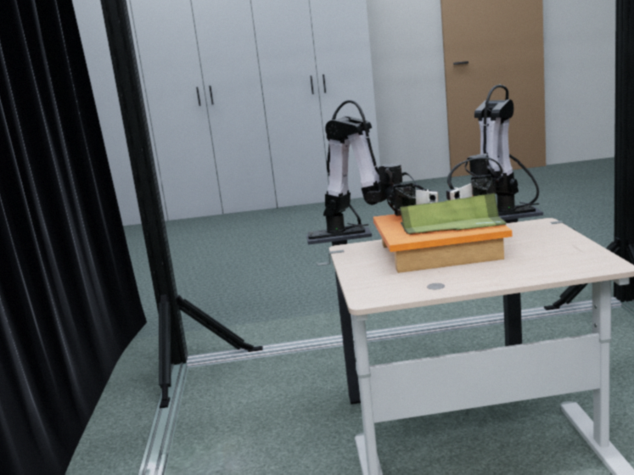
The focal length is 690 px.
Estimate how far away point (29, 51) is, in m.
2.741
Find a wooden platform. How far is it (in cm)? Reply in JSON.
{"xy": [479, 242], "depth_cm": 202.5}
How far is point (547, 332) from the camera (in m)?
3.034
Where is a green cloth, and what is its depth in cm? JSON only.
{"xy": [461, 212], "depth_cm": 212.9}
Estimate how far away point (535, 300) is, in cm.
339.3
